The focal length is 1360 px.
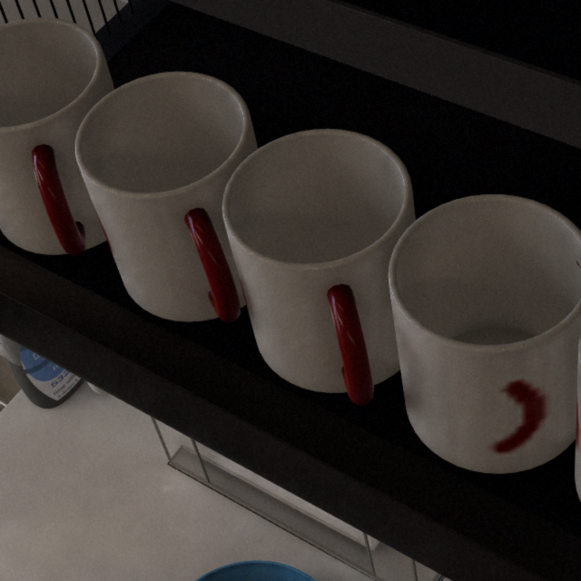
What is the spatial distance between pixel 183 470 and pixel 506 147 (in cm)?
75.8

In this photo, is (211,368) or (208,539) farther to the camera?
(208,539)

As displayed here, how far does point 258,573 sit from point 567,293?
28.65 inches

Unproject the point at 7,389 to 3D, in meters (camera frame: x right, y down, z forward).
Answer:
(-0.342, 0.120, 1.643)

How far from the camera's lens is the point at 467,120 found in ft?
2.410

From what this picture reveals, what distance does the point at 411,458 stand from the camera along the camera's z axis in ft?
1.984

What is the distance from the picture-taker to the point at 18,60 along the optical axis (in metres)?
0.705

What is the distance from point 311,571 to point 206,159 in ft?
2.299

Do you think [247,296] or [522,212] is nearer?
[522,212]

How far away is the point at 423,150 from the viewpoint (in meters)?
0.725

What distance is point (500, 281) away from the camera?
610 mm

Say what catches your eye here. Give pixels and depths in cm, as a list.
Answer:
- clear holder (401,566): 122.8 cm
- mug (332,337): 59.5 cm

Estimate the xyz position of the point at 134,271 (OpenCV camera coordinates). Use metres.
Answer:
(-0.075, -0.009, 0.650)

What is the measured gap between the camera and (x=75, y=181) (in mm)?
673

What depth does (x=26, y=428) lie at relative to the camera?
1457 millimetres

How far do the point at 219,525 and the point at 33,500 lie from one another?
20.1cm

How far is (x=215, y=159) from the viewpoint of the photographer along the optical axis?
2.254 ft

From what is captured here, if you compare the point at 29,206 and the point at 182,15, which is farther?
the point at 182,15
